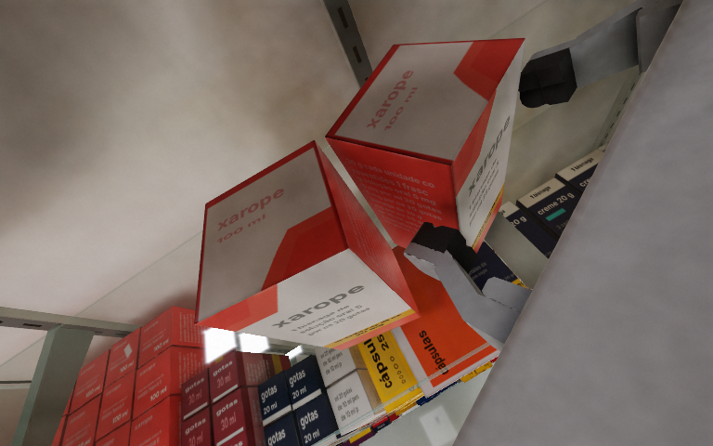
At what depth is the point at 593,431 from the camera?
0.04 metres

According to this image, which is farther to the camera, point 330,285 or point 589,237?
point 330,285

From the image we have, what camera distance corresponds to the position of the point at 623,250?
4.6 centimetres

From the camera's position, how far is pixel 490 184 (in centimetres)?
13.3

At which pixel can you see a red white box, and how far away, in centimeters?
(460,126), 8.5 centimeters

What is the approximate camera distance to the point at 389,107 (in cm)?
10.3

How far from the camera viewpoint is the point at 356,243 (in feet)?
0.29

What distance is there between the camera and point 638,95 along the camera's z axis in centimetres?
6.2

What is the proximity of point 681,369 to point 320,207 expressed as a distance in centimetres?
8.2

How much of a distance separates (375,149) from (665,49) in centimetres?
7.9

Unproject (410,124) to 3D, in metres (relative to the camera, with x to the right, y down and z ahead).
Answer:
(0.020, -0.036, 0.094)

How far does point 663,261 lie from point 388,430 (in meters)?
1.11

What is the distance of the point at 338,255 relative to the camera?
0.256 ft

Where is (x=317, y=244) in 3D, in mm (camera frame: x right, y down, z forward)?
(-12, 7, 82)

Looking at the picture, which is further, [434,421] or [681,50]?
[434,421]

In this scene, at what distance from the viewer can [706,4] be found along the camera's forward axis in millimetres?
63

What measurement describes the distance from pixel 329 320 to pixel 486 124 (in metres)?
0.10

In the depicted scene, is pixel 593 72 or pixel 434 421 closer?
pixel 593 72
